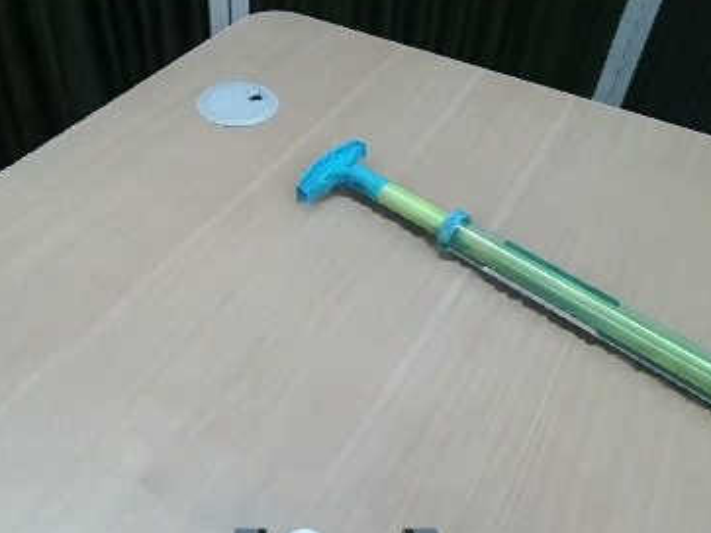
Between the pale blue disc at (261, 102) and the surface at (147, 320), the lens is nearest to the surface at (147, 320).
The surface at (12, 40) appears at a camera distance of 74.8 centimetres.
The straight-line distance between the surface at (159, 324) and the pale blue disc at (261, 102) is 27.2 centimetres.
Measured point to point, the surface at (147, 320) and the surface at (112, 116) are 24.8 centimetres apart.
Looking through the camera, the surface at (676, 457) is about 41.2 centimetres away.
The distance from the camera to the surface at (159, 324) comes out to 44.5 centimetres.
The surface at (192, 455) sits 38.2 centimetres from the camera.
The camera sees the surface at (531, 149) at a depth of 61.8 centimetres.
